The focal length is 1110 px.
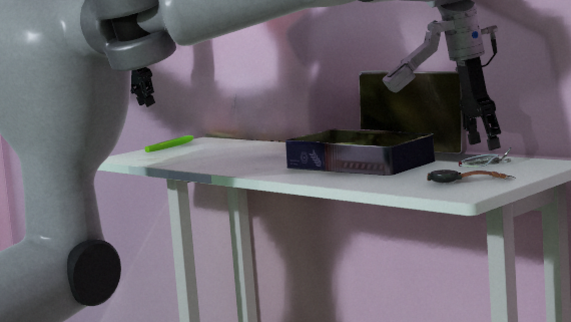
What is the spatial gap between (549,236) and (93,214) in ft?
2.400

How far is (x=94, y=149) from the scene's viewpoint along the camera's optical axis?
5.552 feet

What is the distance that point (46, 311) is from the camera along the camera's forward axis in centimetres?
166.7

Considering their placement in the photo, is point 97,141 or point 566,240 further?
point 566,240

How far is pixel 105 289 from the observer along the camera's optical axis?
5.720 ft

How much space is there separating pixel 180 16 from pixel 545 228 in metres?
0.709

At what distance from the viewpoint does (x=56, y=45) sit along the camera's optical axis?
1.586 meters

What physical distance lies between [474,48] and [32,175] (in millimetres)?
722

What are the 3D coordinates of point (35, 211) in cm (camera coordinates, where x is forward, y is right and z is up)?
(171.5, -38.7, -7.8)

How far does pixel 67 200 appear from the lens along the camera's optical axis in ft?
5.607

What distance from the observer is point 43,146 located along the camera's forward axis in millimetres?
1678

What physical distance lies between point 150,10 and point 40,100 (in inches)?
9.07

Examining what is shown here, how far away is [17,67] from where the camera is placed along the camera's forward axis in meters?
1.606

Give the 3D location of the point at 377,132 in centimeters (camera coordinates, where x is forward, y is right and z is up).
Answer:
(195.6, 16.1, 4.9)

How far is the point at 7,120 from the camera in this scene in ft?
5.534

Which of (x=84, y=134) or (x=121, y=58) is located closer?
(x=121, y=58)

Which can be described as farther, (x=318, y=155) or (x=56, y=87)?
(x=318, y=155)

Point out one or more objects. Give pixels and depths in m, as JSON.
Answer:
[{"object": "brown strap watch", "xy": [450, 175], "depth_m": 1.671}, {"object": "long green strip", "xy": [166, 145], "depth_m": 2.255}]
